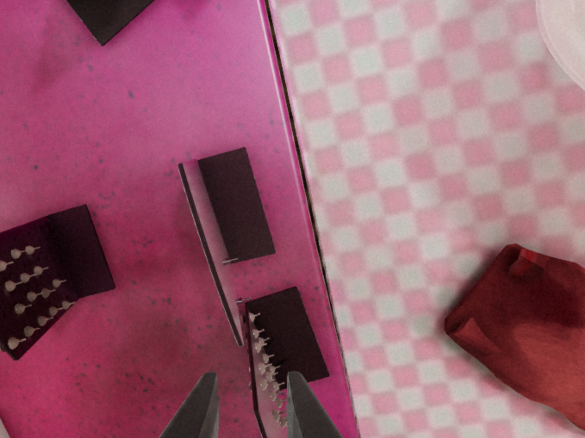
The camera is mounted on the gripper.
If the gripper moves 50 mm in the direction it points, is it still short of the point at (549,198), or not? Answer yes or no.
Yes.

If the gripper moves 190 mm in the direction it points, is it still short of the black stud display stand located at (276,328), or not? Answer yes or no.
No.

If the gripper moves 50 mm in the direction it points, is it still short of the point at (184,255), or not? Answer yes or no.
Yes.

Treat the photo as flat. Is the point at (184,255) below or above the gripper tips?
In the photo, the point at (184,255) is above the gripper tips.

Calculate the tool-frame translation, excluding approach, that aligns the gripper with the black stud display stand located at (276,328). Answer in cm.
It's 1.3 cm right and 7.0 cm down in the gripper's frame.

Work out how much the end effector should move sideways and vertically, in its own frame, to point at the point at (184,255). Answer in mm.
Aligning the claw with the point at (184,255) in gripper coordinates takes 40 mm left and 31 mm down.

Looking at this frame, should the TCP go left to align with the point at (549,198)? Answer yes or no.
No.

